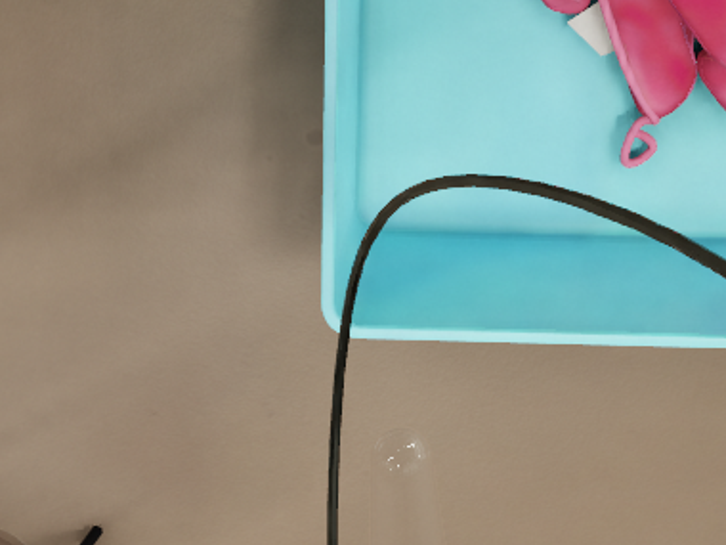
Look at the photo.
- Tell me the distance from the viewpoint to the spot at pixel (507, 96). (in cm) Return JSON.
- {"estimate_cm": 46.6}
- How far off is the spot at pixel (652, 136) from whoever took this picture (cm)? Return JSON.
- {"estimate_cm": 46.4}
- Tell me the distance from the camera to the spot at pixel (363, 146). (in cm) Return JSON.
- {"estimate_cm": 47.4}
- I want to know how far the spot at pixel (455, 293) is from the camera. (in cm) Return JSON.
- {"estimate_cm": 43.0}
